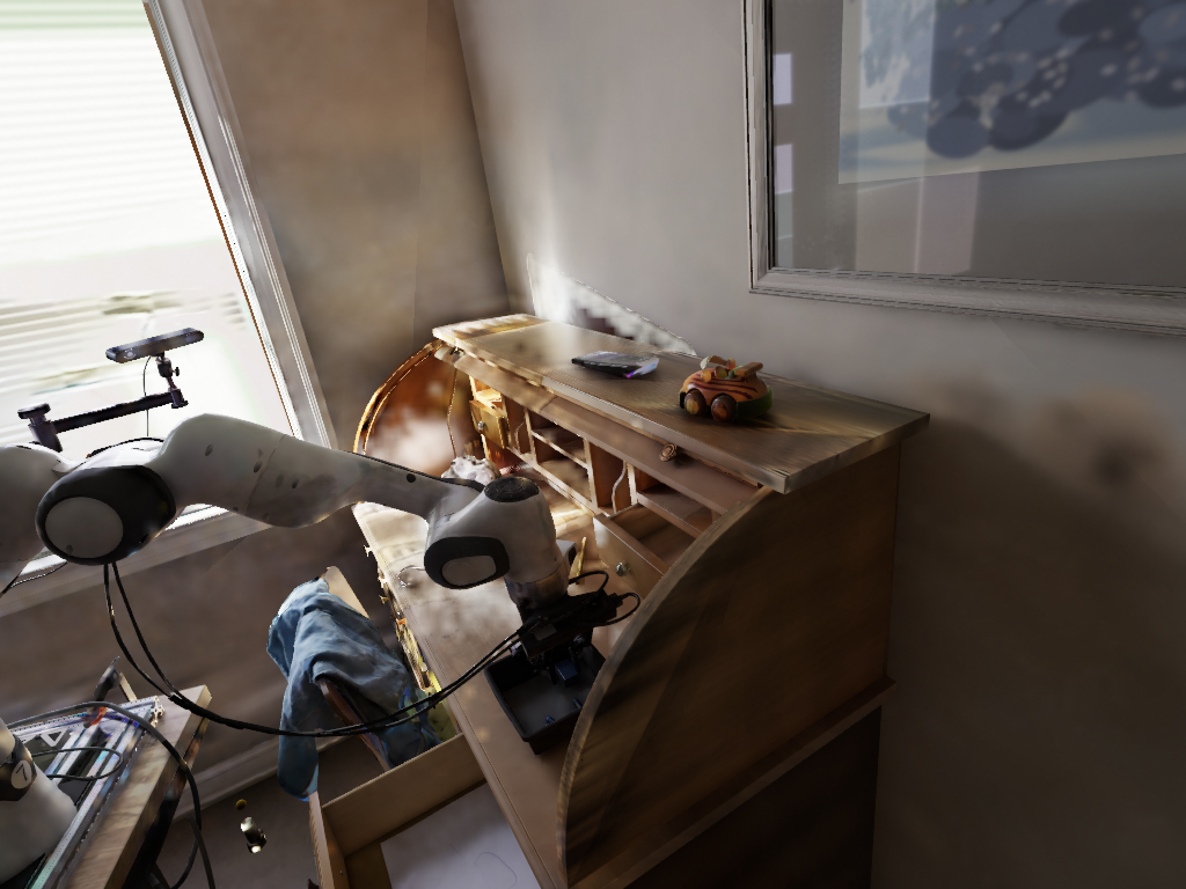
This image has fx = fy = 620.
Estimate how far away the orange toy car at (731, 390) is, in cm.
80.8
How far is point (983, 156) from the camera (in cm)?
61.6
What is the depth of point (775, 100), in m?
0.809
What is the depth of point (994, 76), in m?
0.587
